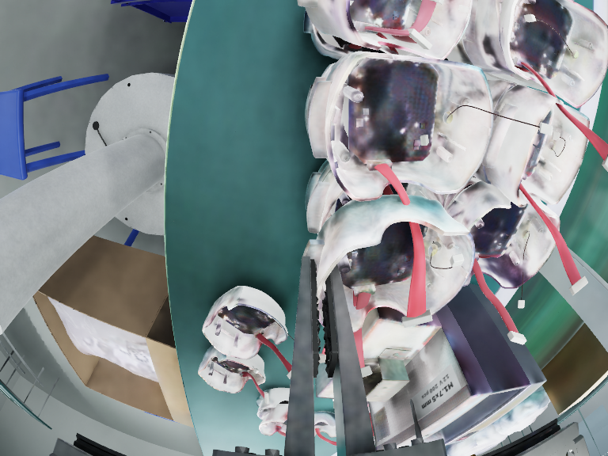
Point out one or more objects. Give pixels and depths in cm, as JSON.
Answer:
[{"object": "white housing", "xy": [230, 313], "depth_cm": 26.9}]

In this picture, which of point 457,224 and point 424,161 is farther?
point 424,161

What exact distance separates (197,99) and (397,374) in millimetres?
270

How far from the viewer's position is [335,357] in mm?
85

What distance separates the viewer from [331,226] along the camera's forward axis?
124mm

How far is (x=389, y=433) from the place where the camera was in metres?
0.18

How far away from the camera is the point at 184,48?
0.16 m

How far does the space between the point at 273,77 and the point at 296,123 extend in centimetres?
4.0

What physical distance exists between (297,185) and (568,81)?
0.743ft

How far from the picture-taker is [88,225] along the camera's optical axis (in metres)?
0.37

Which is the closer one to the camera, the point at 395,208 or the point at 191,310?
the point at 395,208

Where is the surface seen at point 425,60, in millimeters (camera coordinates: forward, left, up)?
(94, -54, 74)

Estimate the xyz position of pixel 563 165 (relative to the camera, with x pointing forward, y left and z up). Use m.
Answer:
(0.120, -0.182, 0.044)

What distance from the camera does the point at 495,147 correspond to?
4.49 inches

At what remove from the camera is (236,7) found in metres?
0.15

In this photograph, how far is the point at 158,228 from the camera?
2.545 ft

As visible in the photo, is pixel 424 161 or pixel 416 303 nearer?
pixel 416 303

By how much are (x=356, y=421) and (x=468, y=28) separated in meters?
0.20
